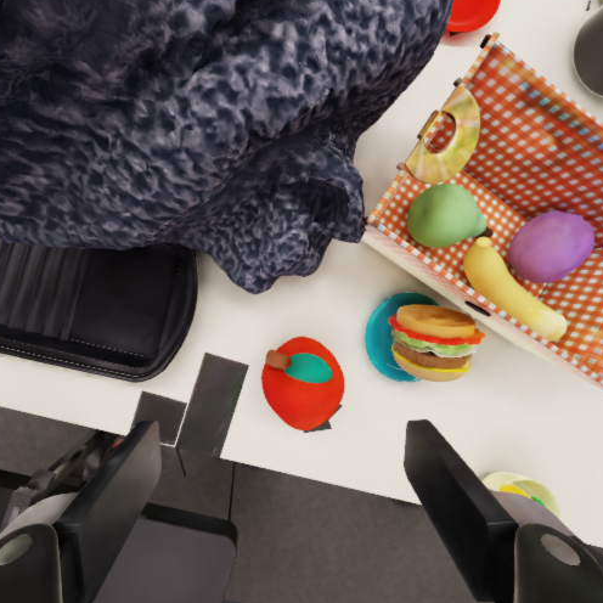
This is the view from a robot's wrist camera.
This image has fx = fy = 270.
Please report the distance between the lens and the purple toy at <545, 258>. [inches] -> 11.4 in
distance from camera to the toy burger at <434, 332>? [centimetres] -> 25.3 cm
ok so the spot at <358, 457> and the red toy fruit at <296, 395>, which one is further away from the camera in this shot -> The spot at <358, 457>
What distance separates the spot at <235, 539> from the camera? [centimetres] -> 29.6 cm
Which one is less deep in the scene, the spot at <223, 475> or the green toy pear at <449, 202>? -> The green toy pear at <449, 202>
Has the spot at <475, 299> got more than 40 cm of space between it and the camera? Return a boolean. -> False
